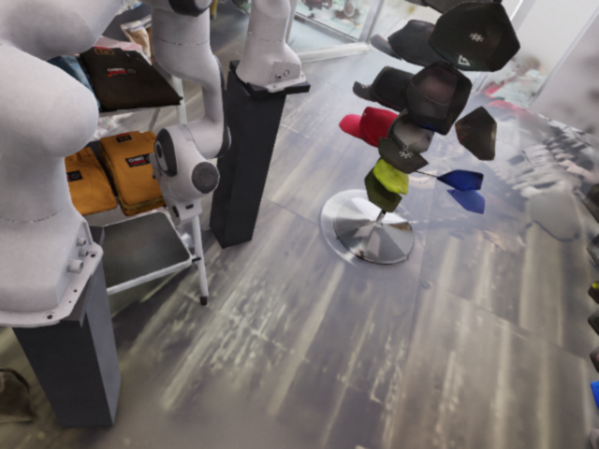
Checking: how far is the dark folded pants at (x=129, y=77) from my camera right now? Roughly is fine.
1.2 m
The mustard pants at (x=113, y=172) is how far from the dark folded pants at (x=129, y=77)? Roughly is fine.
0.3 m
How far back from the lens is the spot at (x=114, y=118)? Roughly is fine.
2.2 m
